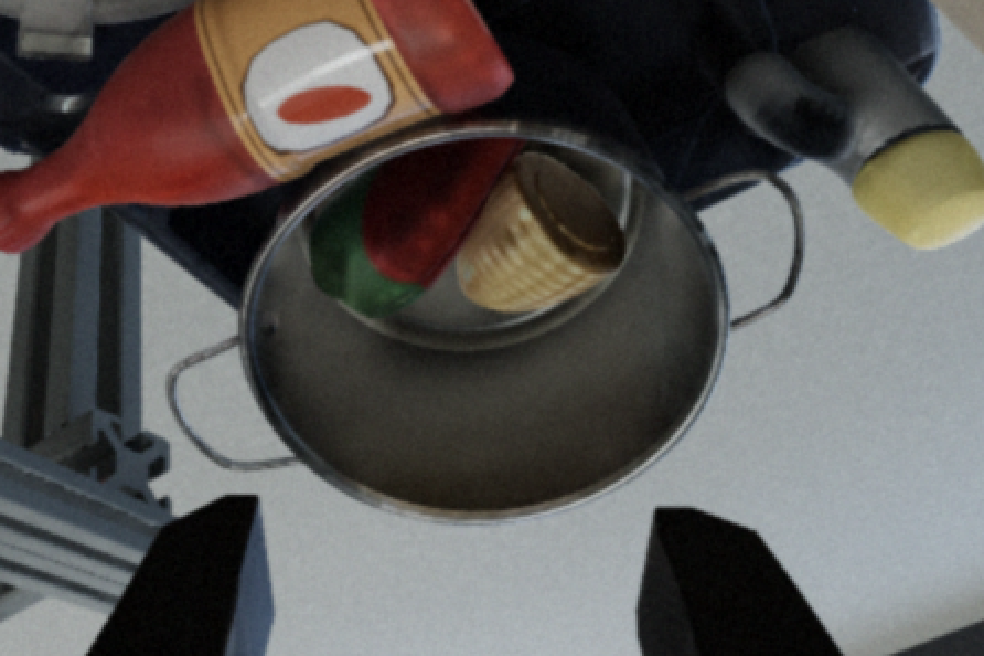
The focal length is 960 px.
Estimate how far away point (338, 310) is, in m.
0.25
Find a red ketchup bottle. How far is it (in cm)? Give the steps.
Pixel: (234, 51)
Opposite edges: (185, 7), (258, 191)
Apparent span = √((258 - 185)² + (191 - 7)²) = 198 px
Real span ≈ 3.4 cm
Distance = focal length × real span / apparent span = 960 × 3.4 / 198 = 16.5 cm
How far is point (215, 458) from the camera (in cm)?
20.8
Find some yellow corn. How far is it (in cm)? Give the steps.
Pixel: (572, 228)
Opposite edges: (500, 311), (586, 182)
Apparent span = √((586 - 500)² + (311 - 182)²) = 155 px
Real span ≈ 3.8 cm
Distance = focal length × real span / apparent span = 960 × 3.8 / 155 = 23.5 cm
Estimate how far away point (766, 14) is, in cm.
20.6
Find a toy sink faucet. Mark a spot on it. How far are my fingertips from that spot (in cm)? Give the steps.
Where the fingertips would meet: at (452, 550), depth ≈ 13.2 cm
Toy sink faucet: at (859, 96), depth ≈ 20.0 cm
Ahead = object depth - fingertip depth = 20.0 - 13.2 = 6.8 cm
Right of the fingertips ≈ 8.7 cm
Down from the fingertips ≈ -7.3 cm
Total distance = √(ahead² + right² + down²) = √(6.8² + 8.7² + (-7.3)²) = 13.2 cm
